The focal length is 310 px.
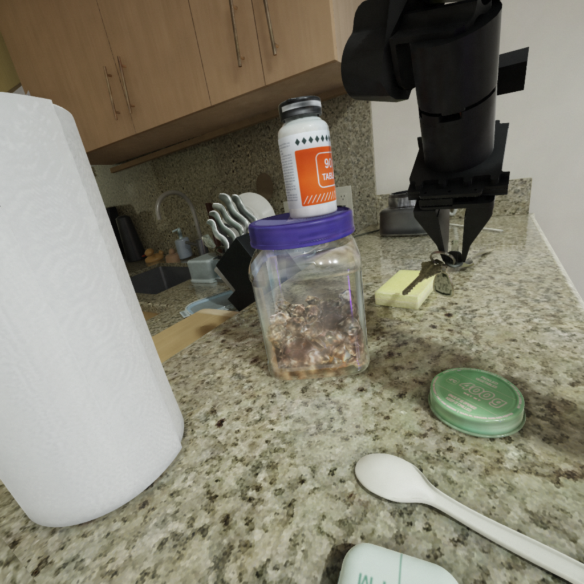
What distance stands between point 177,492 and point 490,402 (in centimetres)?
26.1

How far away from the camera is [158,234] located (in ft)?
6.07

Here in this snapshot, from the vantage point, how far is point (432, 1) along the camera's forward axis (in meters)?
0.24

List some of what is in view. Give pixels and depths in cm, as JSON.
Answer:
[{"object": "white bottle", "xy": [306, 198], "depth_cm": 29.9}, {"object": "clear container", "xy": [319, 291], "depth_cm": 30.3}, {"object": "keys", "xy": [443, 284], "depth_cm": 36.4}, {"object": "white spoon", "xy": [386, 482], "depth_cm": 21.0}]

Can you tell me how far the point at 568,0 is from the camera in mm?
755

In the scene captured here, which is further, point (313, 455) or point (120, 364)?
point (313, 455)

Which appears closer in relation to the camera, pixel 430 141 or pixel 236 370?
pixel 430 141

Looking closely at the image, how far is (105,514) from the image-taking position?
23.3 cm

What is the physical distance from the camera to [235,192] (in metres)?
1.45

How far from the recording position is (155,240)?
74.22 inches

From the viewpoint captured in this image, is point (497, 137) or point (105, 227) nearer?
point (105, 227)

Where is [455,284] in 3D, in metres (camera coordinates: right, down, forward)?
(0.279, -0.012, 0.529)

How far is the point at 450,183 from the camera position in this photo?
11.04 inches

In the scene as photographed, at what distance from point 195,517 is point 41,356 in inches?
5.93

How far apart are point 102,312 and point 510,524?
0.958ft

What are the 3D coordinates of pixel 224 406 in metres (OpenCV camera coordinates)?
(-0.071, 0.121, 0.328)

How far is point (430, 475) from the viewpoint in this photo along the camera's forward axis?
0.22 meters

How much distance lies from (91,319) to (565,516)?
32.0 cm
